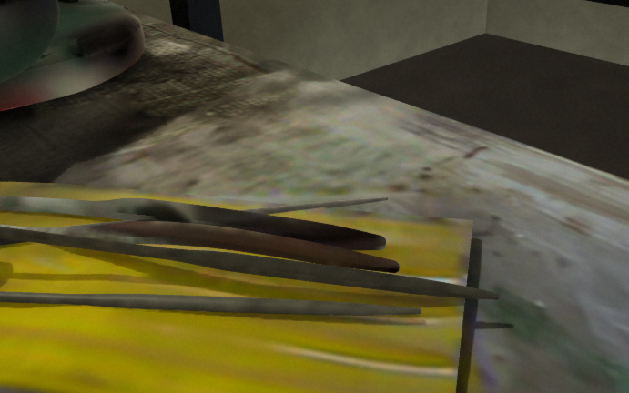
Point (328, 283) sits 14.4 cm from the camera.
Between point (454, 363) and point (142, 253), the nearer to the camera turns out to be point (454, 363).
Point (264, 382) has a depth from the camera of 12.1 cm.
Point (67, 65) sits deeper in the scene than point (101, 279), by 11.2 cm.
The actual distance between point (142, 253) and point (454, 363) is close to 6.8 cm.
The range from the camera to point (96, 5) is 31.7 cm.
